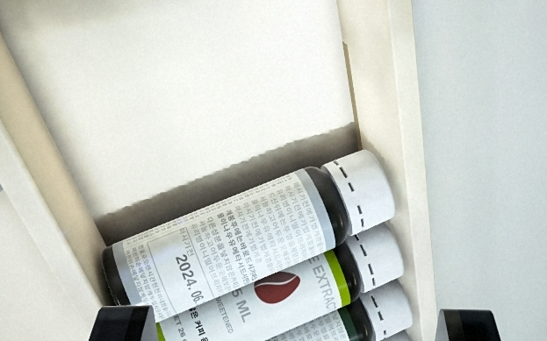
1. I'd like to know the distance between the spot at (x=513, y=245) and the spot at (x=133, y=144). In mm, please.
148 mm
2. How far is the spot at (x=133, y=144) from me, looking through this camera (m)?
0.183 m
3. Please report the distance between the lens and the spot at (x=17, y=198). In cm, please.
15.2 cm
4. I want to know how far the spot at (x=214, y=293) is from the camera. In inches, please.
7.4 in
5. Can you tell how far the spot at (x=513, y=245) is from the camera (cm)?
25.7 cm
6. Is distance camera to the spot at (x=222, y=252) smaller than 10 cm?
no
